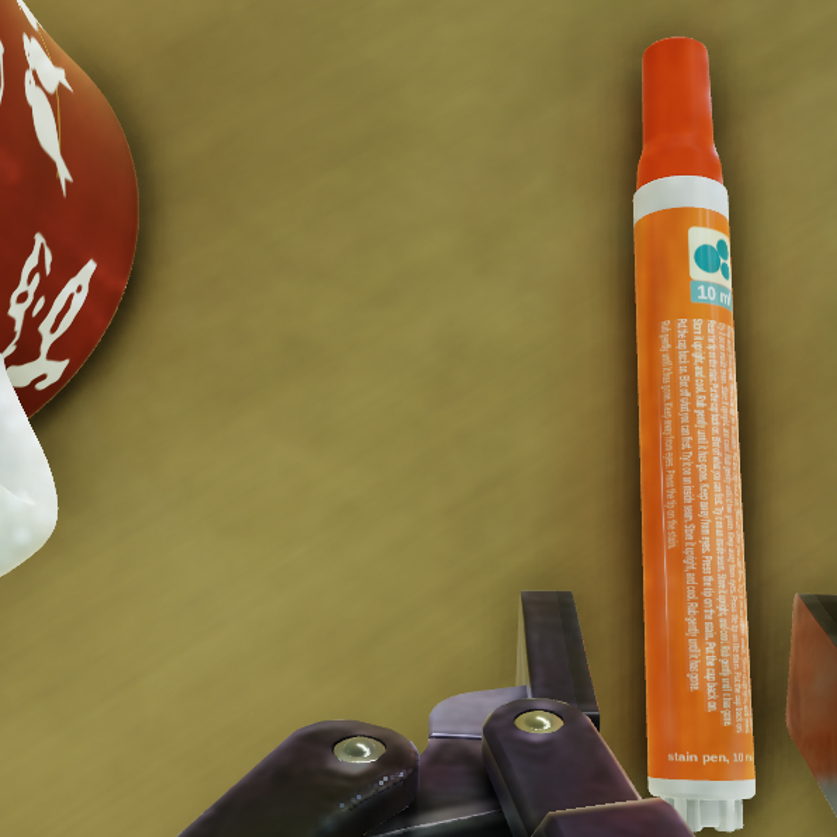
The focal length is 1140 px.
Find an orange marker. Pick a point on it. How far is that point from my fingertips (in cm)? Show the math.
Where the fingertips would meet: pixel (679, 654), depth ~ 16.7 cm
Orange marker: pixel (680, 743), depth ~ 17.0 cm
Forward = object depth - fingertip depth = 17.0 - 16.7 = 0.3 cm
Right of the fingertips ~ 0.1 cm
Down from the fingertips ~ 1.4 cm
Distance = sqrt(forward**2 + right**2 + down**2) = sqrt(0.3**2 + 0.1**2 + 1.4**2) = 1.4 cm
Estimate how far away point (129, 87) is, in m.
0.22
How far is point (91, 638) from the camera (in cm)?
18.8
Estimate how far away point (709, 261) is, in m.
0.19
